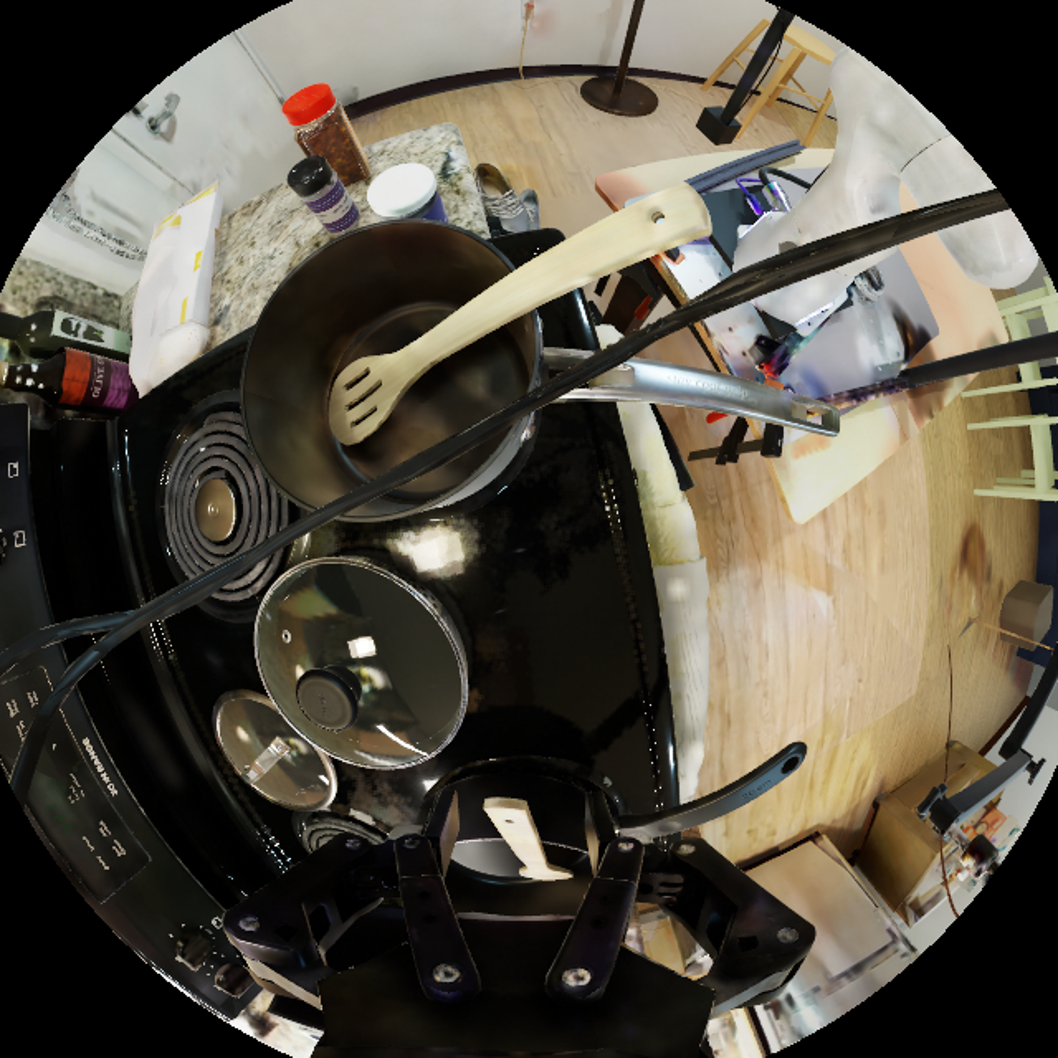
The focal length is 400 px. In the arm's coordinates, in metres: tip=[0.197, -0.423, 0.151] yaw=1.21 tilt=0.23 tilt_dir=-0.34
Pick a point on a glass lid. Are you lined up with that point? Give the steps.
Glass lid: at (343, 663)
Where the gripper would land: (523, 644)
Gap right in the picture ≈ -0.141 m
Gap up in the picture ≈ -0.002 m
Picture right, in the arm's axes = (cos(yaw), sin(yaw)) = (cos(1.21), sin(1.21)) = (0.353, 0.936)
Picture up, in the arm's axes = (-sin(yaw), cos(yaw)) = (-0.936, 0.353)
Move = gap right × picture right + gap up × picture up = -0.141 × (0.353, 0.936) + (-0.002) × (-0.936, 0.353) = (-0.048, -0.133) m
Target = tip + move = (0.197, -0.423) + (-0.048, -0.133) = (0.149, -0.556) m
Length of the move = √((-0.048)² + (-0.133)²) = 0.141 m
Lined up (within 0.02 m)? 0.141 ≥ 0.02, so no
